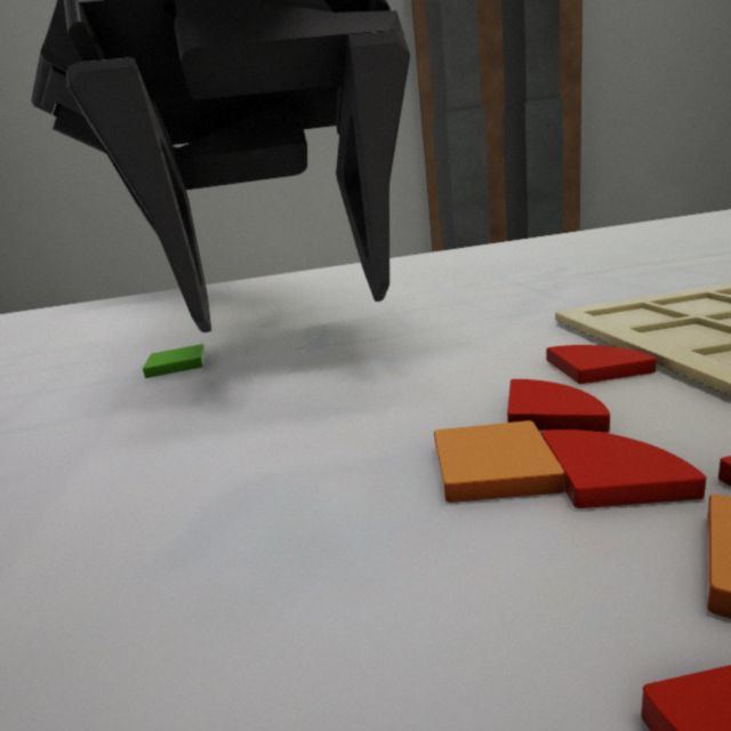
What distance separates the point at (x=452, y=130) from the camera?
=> 58.0 cm.
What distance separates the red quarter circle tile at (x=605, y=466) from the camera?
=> 10.1 cm.
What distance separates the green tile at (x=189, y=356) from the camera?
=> 22.3 cm.
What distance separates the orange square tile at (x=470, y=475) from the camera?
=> 10.5 cm.
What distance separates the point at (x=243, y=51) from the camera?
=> 15.2 cm.
